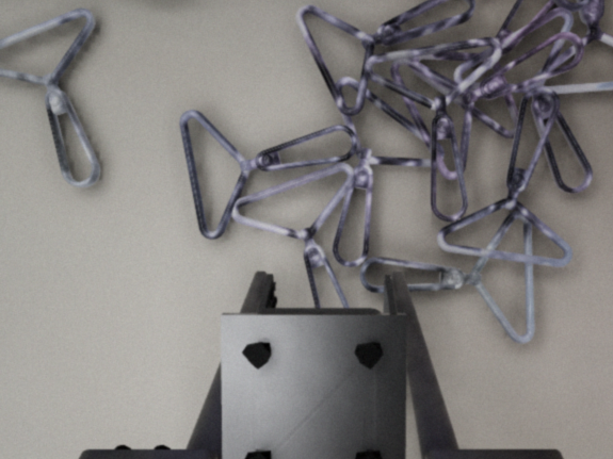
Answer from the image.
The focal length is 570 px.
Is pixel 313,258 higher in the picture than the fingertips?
Yes.
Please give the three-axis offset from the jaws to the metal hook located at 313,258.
6 mm left, then 10 mm up, then 16 mm forward.
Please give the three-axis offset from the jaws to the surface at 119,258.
80 mm left, then 6 mm up, then 23 mm forward.
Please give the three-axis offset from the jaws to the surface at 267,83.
24 mm left, then 65 mm up, then 53 mm forward.
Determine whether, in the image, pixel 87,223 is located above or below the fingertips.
Above.
